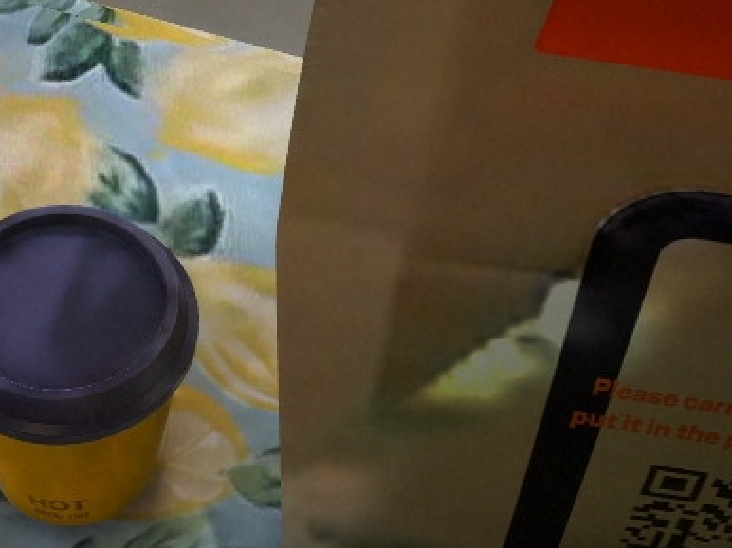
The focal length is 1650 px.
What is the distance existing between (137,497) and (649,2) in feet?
1.134

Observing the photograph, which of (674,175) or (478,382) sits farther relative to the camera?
(478,382)

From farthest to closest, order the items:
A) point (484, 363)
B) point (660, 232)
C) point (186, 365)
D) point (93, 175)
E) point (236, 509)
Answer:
point (93, 175)
point (236, 509)
point (186, 365)
point (484, 363)
point (660, 232)

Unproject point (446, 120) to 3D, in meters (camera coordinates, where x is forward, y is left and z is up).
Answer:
(0.444, -0.022, 0.041)

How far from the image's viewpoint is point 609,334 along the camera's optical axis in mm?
513

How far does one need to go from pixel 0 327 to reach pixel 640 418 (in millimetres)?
217

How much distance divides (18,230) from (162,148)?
18.0 cm

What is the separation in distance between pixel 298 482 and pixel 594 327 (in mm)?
143

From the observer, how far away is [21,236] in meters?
0.580

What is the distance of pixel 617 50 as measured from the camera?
0.418m

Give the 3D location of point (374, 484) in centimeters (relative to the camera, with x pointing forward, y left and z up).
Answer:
(59.6, -0.3, -7.6)

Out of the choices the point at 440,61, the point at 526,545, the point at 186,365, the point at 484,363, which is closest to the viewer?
the point at 440,61

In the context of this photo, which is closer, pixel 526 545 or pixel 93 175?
pixel 526 545

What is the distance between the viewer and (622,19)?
0.409 meters

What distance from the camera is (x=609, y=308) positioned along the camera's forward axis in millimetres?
503

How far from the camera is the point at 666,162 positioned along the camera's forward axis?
45.0 centimetres

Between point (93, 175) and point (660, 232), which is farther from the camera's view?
point (93, 175)

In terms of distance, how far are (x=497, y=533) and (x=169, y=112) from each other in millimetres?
265

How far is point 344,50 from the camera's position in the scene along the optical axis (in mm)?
426

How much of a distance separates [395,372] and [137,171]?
0.247m

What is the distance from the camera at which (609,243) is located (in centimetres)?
47.9

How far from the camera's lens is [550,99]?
1.427 feet

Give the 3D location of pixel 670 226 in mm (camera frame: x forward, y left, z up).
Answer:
(471, -87, 14)
